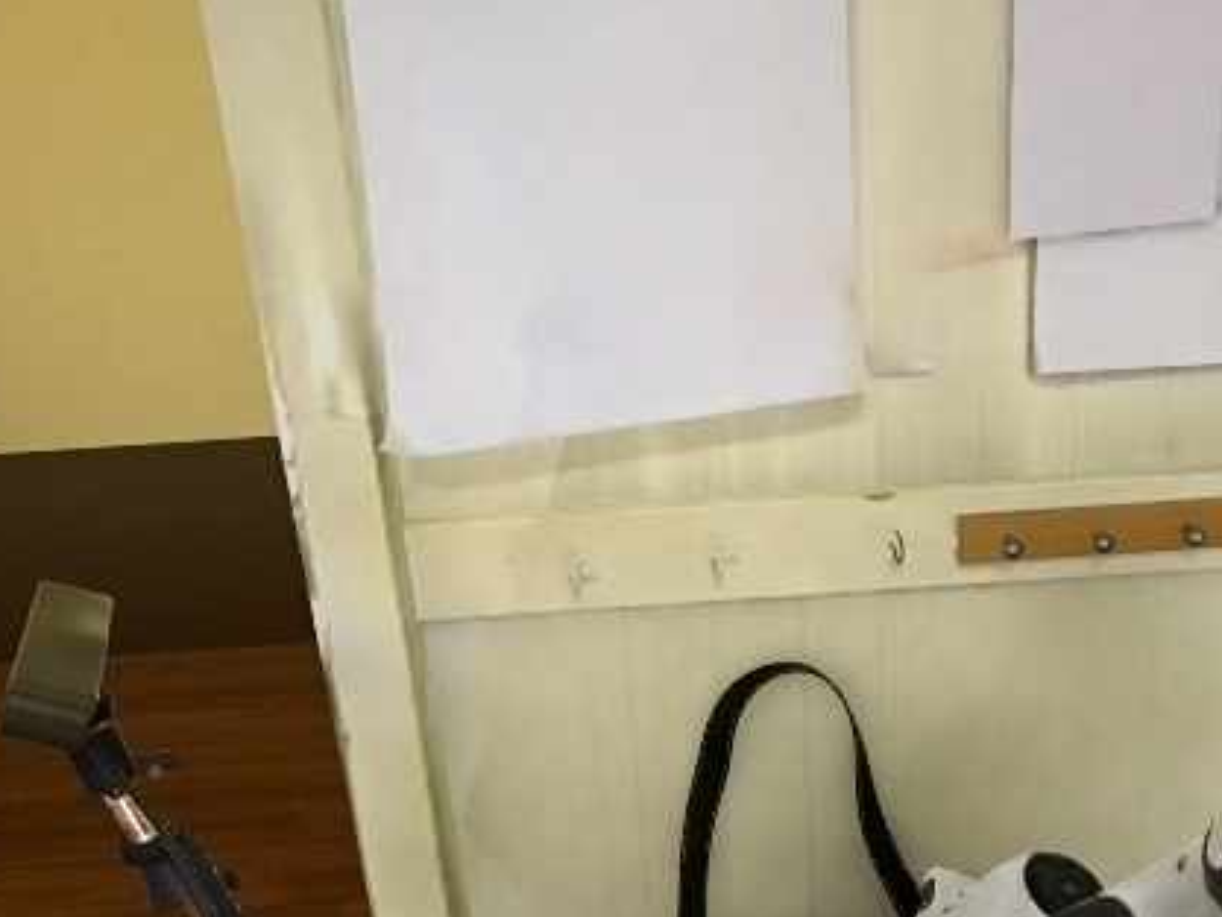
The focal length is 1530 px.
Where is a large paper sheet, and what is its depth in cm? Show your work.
Pixel: (663, 256)
Edge pixels: (357, 132), (849, 105)
Size in pixels = sqrt((849 - 357)^2 + (132 - 105)^2) = 493 px
Real size ≈ 37.7 cm
Depth = focal length * real size / size in pixels = 1530 * 37.7 / 493 = 117.0 cm
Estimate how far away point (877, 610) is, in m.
1.406
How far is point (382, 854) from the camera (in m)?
1.466
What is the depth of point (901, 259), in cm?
127.0
